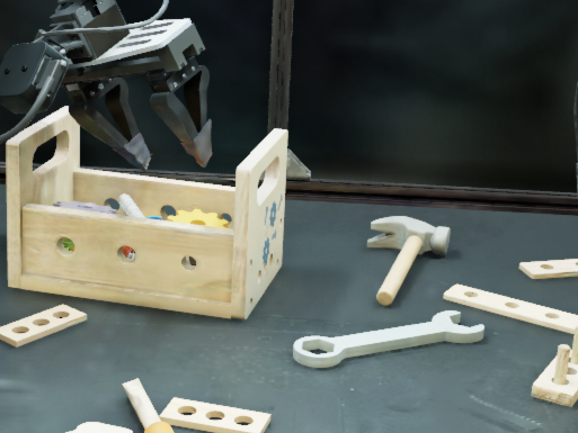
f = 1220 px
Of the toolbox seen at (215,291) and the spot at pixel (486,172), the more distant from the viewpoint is the spot at pixel (486,172).
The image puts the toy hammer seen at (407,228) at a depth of 113.7 cm.
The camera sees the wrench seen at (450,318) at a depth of 99.0 cm.
